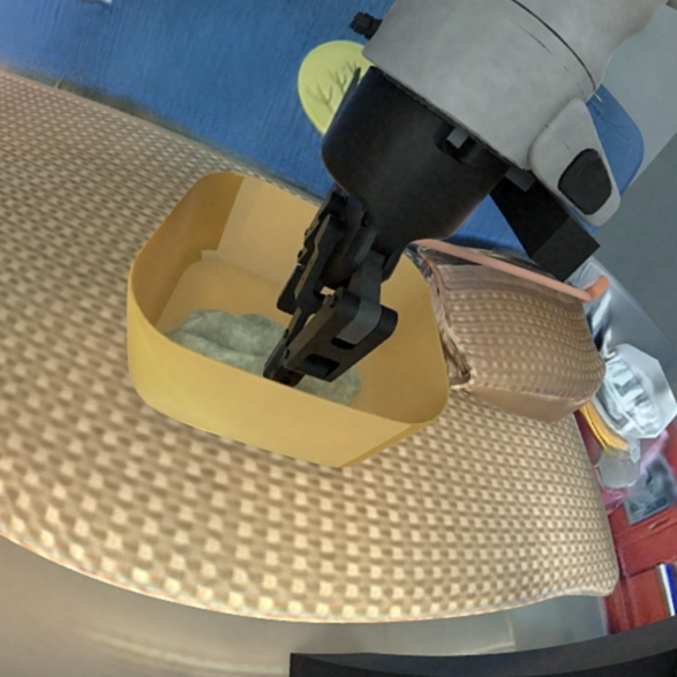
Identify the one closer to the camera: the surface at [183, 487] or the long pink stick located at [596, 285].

the surface at [183, 487]

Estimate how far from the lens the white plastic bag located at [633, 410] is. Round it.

67 cm

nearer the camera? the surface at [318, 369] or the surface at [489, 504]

the surface at [318, 369]

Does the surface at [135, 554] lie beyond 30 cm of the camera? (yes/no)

no

